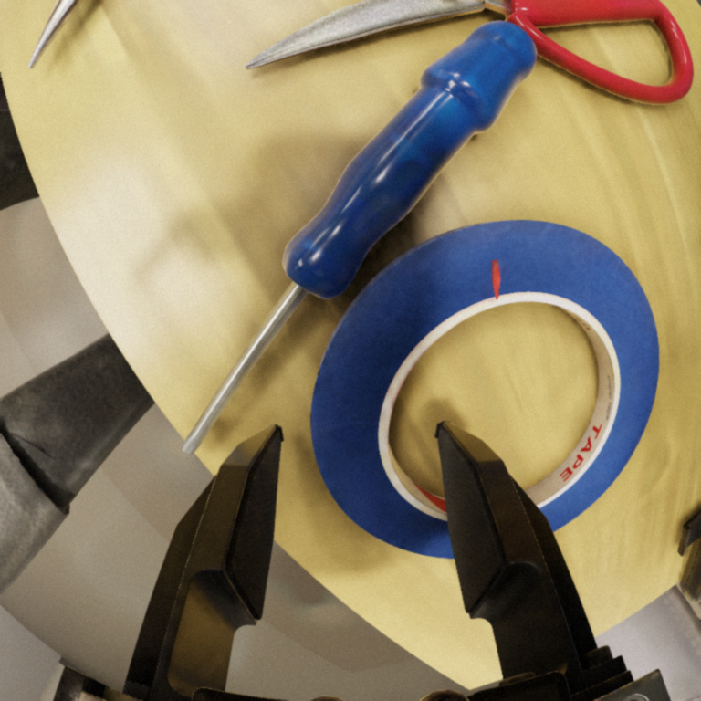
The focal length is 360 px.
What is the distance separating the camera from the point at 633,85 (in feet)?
0.21

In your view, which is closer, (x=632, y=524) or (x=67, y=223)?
(x=67, y=223)

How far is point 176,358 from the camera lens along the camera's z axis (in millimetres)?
104

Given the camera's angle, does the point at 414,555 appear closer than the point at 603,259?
No

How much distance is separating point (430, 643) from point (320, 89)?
0.867 ft

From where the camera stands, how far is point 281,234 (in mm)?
92

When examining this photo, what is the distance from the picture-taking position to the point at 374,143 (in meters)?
0.07

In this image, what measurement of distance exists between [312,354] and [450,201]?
5.8 centimetres

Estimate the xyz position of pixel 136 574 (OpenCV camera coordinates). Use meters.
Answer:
(-0.831, 0.870, 1.026)

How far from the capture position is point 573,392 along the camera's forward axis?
4.20 inches

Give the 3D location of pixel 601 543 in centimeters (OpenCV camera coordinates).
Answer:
(12.9, 10.0, 13.4)

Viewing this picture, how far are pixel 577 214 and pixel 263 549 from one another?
12.4cm

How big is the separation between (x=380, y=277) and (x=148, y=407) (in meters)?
0.22

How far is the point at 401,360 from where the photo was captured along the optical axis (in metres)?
0.09

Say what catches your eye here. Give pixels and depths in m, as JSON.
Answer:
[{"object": "blue screwdriver", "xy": [374, 203], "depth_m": 0.073}, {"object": "blue tape roll", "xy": [372, 346], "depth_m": 0.090}]

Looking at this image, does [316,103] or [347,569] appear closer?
[316,103]

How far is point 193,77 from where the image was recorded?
0.251ft

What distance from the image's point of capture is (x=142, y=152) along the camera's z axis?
3.29 inches
